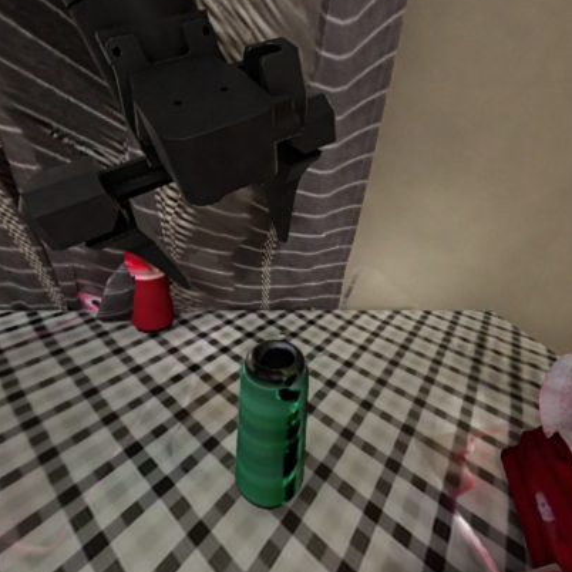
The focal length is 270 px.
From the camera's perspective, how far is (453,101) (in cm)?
33.7

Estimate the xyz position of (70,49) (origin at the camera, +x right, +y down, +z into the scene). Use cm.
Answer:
(-18.0, -19.8, 24.9)

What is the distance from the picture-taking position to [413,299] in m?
0.458

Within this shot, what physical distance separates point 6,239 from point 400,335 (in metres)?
0.488

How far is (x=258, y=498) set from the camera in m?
0.169

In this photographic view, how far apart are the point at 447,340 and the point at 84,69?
50.8cm

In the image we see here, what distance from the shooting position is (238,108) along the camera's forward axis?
0.110 m

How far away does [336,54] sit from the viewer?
0.303 m

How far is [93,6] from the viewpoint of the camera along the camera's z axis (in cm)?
12.0

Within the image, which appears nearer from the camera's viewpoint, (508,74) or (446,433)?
(446,433)

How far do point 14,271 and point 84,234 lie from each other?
286 mm

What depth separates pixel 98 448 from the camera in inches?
8.25

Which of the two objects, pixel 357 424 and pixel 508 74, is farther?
pixel 508 74

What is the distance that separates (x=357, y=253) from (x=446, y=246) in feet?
0.473

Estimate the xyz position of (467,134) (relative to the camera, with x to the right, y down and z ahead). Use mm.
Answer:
(238, -192, 355)

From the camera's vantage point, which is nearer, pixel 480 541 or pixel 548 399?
pixel 480 541

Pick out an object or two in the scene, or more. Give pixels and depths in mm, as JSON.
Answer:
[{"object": "green cylinder", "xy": [271, 370], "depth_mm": 139}]

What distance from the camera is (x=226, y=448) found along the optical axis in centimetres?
21.5
